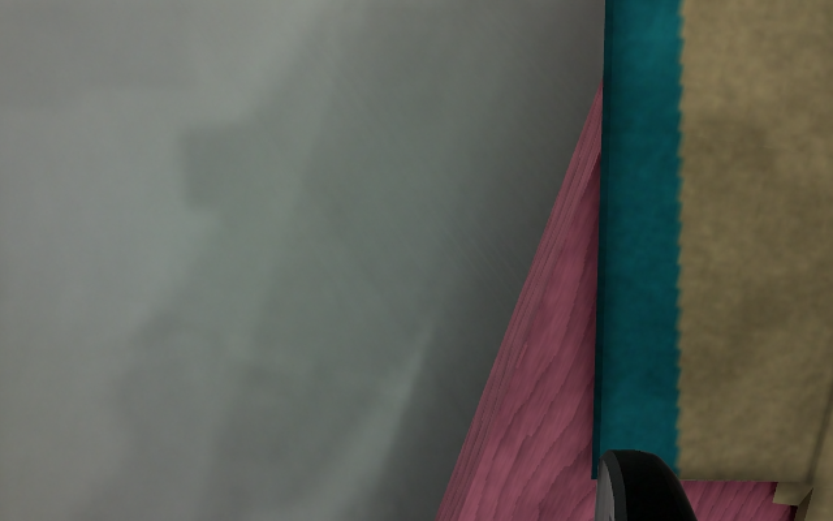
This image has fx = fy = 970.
point [508, 206] observed depth ... 10.8 inches.
lateral correction for point [508, 206] ... Left.
distance from fingertips to point [149, 145] ... 7.8 inches.
gap fingertips point [348, 155] ... 6.8 inches.
